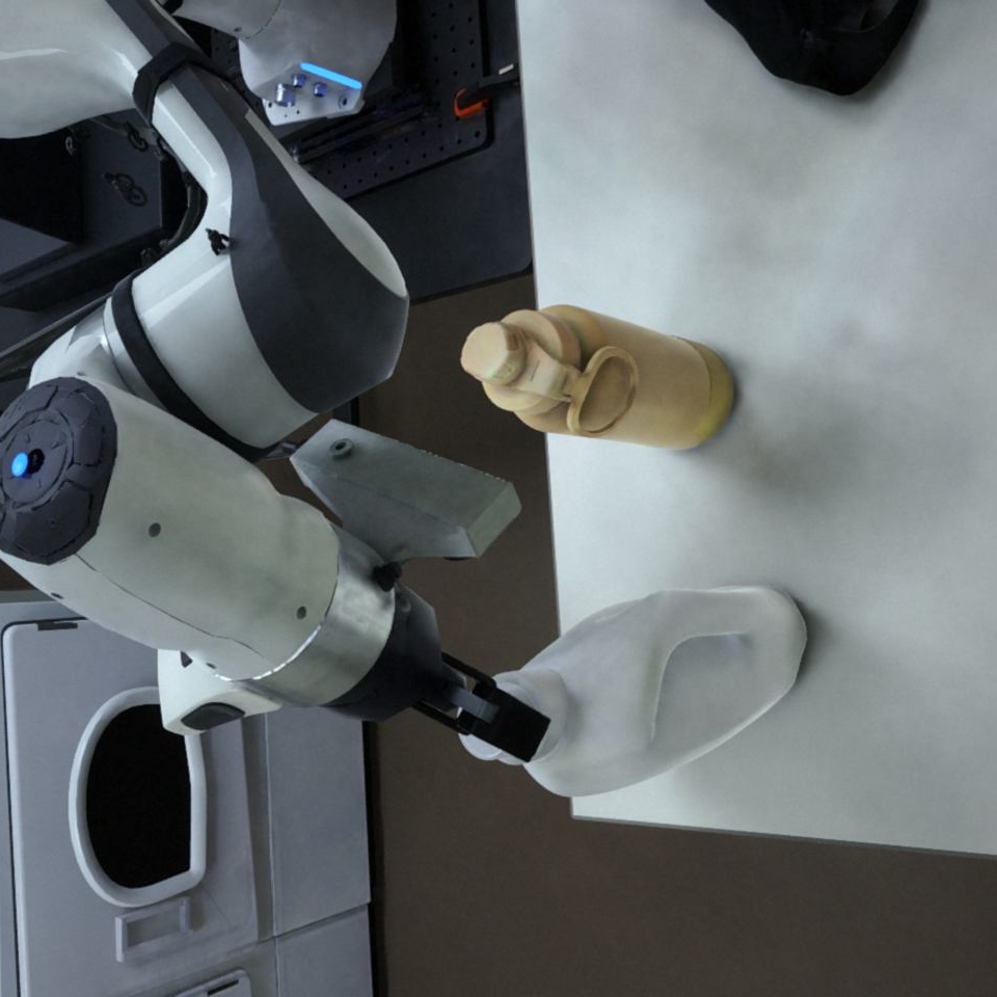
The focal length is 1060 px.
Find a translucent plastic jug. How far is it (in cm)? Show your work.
Location: (613, 724)
Edges: (616, 603), (681, 765)
Apparent size = sqrt((681 - 616)^2 + (765 - 603)^2) = 175 px
True size ≈ 11.9 cm
Distance = focal length * true size / apparent size = 1060 * 11.9 / 175 = 72.1 cm
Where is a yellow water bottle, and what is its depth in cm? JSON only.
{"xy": [603, 380], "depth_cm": 72.8}
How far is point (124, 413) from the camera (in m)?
0.38
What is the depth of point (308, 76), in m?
1.16
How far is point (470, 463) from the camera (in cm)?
225.8
